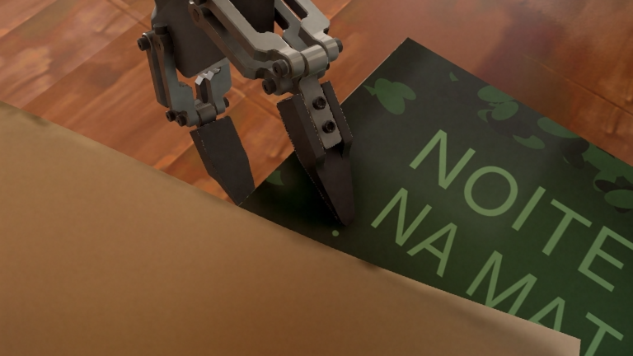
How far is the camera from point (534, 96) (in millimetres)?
1298

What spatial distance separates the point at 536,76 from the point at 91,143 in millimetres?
1326

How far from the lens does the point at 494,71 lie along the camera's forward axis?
1328 mm

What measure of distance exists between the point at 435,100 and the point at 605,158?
83 mm

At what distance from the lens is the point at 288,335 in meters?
0.119

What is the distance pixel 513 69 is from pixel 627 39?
31.7 centimetres

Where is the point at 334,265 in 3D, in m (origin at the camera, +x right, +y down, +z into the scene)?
(0.004, 0.020, 0.132)

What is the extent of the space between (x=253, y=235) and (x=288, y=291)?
16mm

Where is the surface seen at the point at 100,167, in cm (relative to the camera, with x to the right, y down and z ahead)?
(-5.0, -0.2, 13.8)

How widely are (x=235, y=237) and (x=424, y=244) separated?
0.136 meters

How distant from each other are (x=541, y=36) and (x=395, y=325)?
4.637ft

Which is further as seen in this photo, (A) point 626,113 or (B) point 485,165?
(A) point 626,113

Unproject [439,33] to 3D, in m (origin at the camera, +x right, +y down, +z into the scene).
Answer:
(0.287, -0.336, 1.376)

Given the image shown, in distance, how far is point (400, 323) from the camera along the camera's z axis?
12.6 cm

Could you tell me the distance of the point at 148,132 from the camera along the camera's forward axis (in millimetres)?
1186

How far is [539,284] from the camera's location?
24.3 centimetres

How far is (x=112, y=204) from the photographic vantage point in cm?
13.1

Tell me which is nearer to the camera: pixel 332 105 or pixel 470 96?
pixel 332 105

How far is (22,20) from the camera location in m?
1.314

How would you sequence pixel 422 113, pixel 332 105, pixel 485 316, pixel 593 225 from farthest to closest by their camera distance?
pixel 422 113, pixel 593 225, pixel 332 105, pixel 485 316

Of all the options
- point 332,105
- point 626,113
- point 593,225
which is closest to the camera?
point 332,105

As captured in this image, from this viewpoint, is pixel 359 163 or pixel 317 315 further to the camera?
pixel 359 163

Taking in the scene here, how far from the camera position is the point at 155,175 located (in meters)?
0.139
